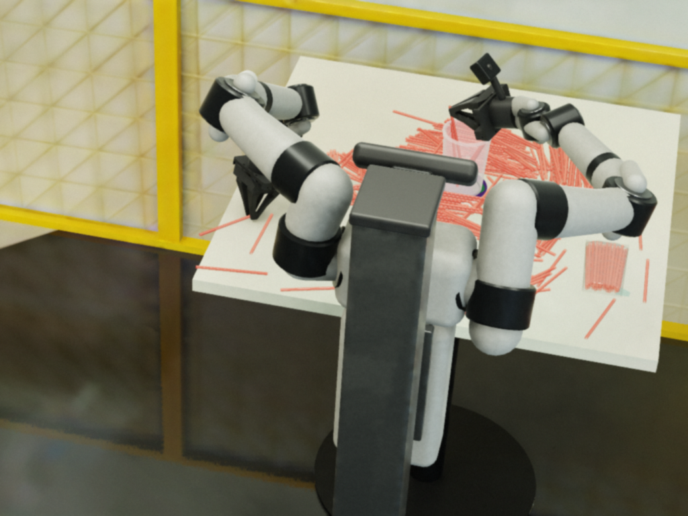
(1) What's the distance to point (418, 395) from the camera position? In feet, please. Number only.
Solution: 8.0
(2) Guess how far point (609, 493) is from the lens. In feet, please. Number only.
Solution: 11.4
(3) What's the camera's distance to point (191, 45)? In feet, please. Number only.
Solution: 12.4
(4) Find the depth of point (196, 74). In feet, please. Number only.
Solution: 12.5
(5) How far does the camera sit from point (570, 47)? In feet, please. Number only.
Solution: 11.6
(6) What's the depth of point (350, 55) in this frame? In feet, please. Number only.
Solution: 12.1
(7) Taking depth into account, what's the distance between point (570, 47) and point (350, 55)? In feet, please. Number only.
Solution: 1.7
